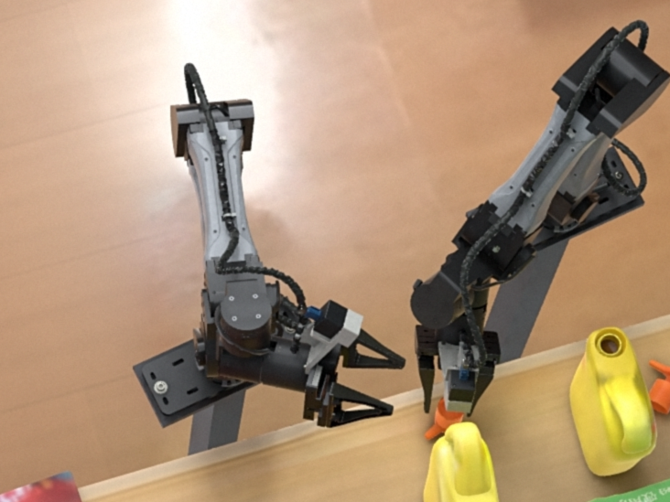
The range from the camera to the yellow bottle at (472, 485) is 4.3 metres.
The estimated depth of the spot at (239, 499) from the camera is 4.5 metres.
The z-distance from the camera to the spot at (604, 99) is 4.3 metres.
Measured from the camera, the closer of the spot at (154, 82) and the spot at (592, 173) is the spot at (592, 173).
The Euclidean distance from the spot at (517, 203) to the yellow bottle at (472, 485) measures 0.3 metres.
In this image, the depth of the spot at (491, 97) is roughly 5.4 metres.
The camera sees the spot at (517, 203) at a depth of 4.3 metres.
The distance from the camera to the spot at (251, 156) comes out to 5.4 metres.
